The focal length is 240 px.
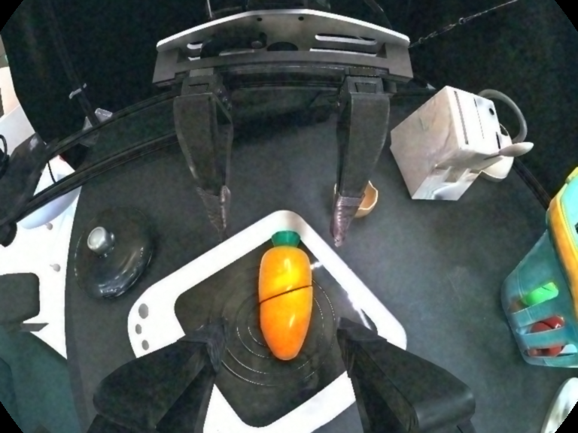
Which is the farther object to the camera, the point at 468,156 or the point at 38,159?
the point at 38,159

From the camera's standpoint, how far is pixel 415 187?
0.239 meters

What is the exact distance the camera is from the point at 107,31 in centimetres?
23.2

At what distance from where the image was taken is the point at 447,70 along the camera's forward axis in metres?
0.383

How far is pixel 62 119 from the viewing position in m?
0.320

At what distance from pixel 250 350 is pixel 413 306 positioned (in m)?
0.148

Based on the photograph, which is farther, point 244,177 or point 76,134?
point 76,134

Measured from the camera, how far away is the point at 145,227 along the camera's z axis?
21.5 cm

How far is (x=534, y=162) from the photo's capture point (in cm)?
26.7

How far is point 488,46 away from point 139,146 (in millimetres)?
654

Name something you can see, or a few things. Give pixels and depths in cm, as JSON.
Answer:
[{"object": "toy lid", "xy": [108, 255], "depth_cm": 19.0}, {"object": "toy knife block", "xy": [442, 129], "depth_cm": 17.9}, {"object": "toy spoon", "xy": [522, 149], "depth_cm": 11.8}]

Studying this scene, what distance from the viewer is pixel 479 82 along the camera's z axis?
321mm

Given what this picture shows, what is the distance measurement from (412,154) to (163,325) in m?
0.295

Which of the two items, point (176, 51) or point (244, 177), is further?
point (244, 177)

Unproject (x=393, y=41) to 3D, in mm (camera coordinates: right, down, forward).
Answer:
(60, -100, 100)

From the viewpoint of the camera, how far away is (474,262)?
206 millimetres

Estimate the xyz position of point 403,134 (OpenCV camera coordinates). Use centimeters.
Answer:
(14.2, -10.2, 25.6)

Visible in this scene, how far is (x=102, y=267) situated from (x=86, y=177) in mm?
196
